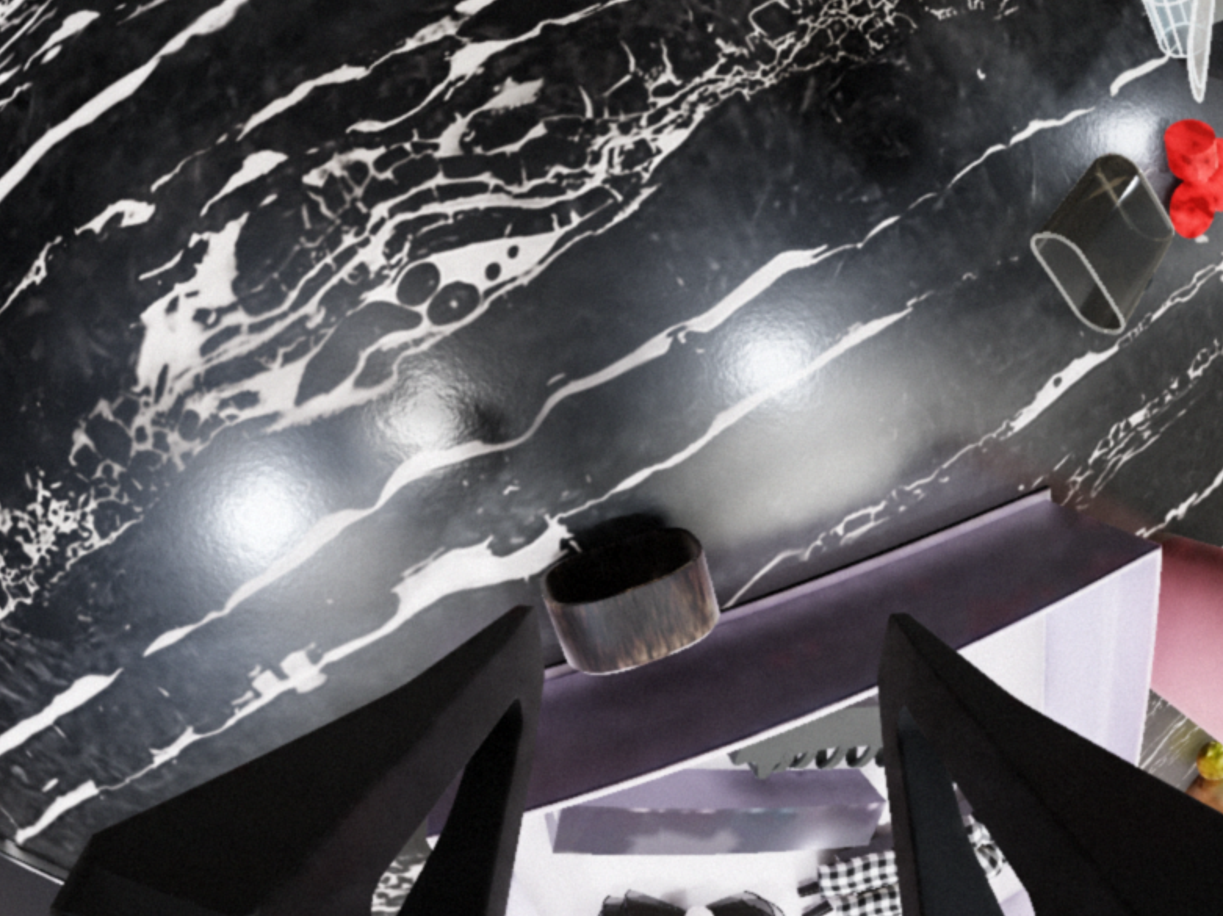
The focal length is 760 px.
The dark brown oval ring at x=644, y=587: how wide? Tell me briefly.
About 4.1 centimetres, judging by the image.

